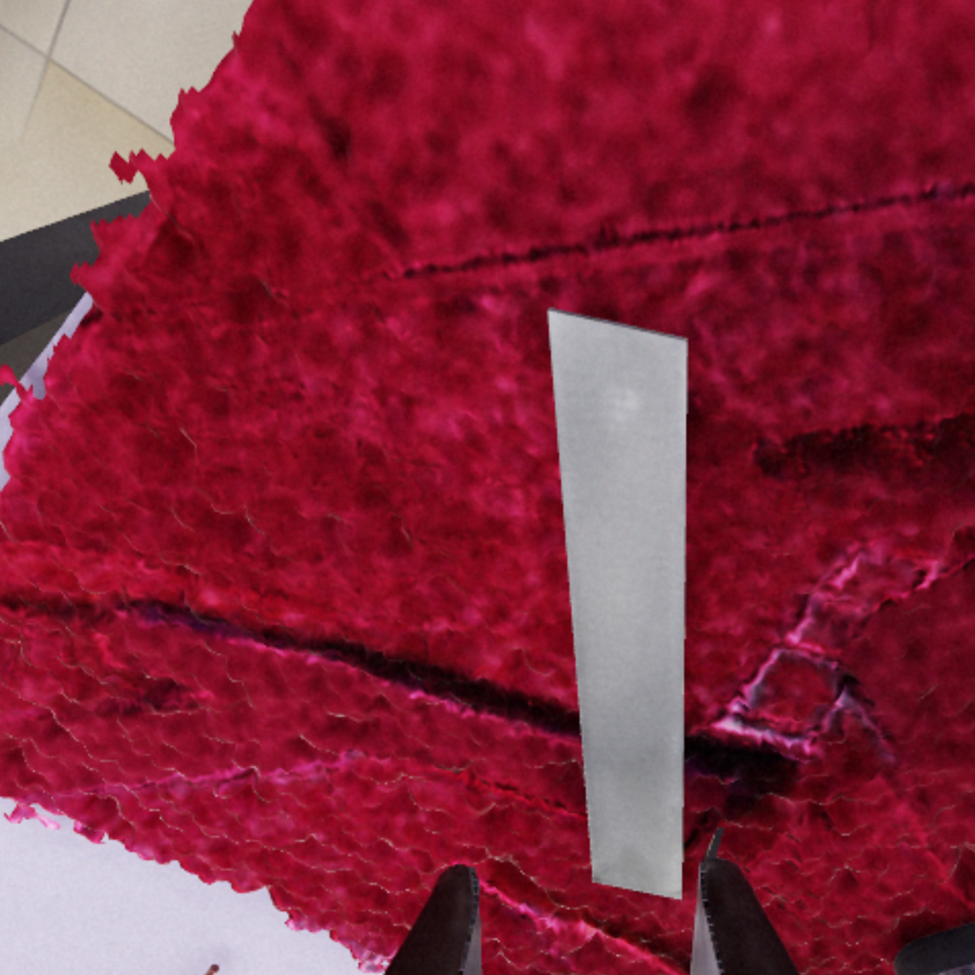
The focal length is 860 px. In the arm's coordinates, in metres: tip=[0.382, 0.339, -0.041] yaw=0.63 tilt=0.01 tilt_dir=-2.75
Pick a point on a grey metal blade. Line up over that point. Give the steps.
Grey metal blade: pixel (625, 459)
Going straight down, the gripper lands at: (597, 699)
Gap right in the picture ≈ 0.003 m
Gap up in the picture ≈ 0.038 m
Picture right, in the arm's axes = (cos(yaw), sin(yaw)) = (cos(0.63), sin(0.63)) = (0.808, 0.589)
Picture up, in the arm's axes = (-sin(yaw), cos(yaw)) = (-0.589, 0.808)
Move = gap right × picture right + gap up × picture up = 0.003 × (0.808, 0.589) + 0.038 × (-0.589, 0.808) = (-0.020, 0.032) m
New position = tip + move = (0.382, 0.339) + (-0.020, 0.032) = (0.362, 0.371) m
Distance to move = √((-0.020)² + 0.032²) = 0.038 m
Lined up already (within 0.02 m)? 0.038 ≥ 0.02, so no
